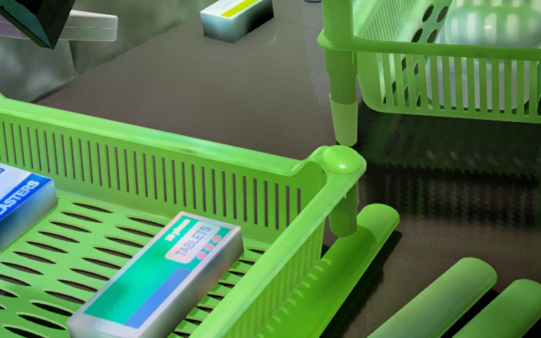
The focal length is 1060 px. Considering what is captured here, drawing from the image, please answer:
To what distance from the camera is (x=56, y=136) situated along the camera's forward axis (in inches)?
25.37

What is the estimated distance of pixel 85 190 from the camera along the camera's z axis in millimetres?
647

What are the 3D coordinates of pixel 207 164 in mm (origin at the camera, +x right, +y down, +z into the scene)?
(-35, -3, 592)

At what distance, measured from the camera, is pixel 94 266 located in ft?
1.904

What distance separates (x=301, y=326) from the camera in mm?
498

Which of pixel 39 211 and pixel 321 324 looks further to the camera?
pixel 39 211

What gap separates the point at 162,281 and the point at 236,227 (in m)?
0.056

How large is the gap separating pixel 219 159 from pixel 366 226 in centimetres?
9.0

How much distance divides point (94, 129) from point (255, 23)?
0.788 feet

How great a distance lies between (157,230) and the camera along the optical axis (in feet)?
1.981

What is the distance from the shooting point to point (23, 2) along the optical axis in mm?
423

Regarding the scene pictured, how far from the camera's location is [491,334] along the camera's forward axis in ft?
1.583

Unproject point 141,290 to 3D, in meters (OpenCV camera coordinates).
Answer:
(-0.065, 0.061, 0.531)

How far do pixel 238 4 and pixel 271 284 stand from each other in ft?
1.208

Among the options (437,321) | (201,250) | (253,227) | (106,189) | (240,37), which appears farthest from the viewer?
(240,37)

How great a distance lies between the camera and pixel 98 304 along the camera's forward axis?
524mm

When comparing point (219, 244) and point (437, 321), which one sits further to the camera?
point (219, 244)
